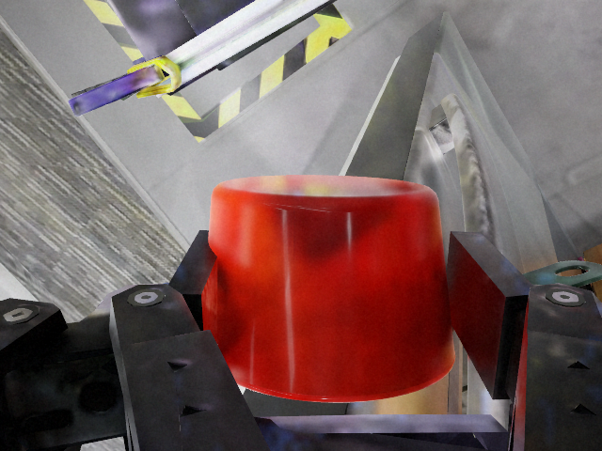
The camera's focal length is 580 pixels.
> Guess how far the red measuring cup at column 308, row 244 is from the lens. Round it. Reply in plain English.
Its depth is about 11 centimetres.
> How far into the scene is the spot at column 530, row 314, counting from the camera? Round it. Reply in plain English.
That's 9 centimetres.
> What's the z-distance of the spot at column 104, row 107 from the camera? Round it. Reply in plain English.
Somewhere near 153 centimetres.
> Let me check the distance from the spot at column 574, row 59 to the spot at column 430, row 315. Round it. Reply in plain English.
About 124 centimetres.
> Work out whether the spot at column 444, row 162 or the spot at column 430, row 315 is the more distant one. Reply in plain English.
It would be the spot at column 444, row 162.
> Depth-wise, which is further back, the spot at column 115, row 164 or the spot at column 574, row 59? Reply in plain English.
The spot at column 115, row 164 sits farther back.
